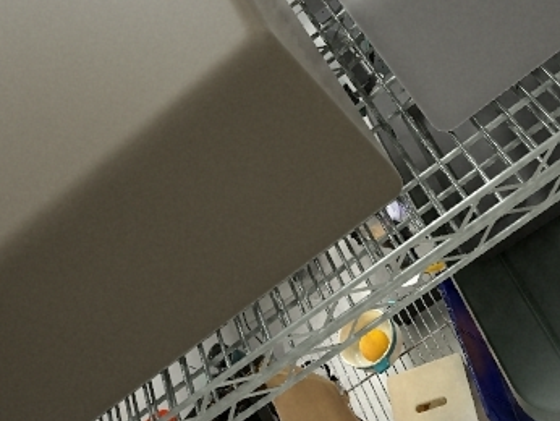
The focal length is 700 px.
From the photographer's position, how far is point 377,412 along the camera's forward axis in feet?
7.17

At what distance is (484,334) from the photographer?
0.71m

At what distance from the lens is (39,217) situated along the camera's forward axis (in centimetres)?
42.9

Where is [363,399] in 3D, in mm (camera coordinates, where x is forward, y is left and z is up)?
(2236, -268, -606)

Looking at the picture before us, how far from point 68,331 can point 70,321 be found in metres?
0.01

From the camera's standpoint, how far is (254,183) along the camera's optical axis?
45.7cm

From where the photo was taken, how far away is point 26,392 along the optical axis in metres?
0.53

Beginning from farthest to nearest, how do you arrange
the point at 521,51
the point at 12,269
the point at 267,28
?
the point at 521,51 → the point at 12,269 → the point at 267,28

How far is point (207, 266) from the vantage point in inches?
19.64

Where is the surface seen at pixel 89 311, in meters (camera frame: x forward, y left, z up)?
(0.492, 0.130, -0.070)

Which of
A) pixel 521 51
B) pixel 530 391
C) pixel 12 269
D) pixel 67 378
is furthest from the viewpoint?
pixel 530 391

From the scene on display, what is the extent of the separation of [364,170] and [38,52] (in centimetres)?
25.4

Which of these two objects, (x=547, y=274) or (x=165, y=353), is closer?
(x=165, y=353)

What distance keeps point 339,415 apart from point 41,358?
947 millimetres

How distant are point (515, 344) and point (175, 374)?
157.4cm

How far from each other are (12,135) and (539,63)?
0.37m

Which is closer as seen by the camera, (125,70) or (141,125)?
(141,125)

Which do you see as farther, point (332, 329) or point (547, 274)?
point (547, 274)

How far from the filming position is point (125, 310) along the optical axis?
1.651 ft

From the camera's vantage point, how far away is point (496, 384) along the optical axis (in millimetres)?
1228

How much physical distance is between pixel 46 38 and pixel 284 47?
0.22m

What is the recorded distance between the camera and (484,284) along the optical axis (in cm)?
73.7

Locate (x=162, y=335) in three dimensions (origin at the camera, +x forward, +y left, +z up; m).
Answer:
(0.538, 0.088, -0.095)
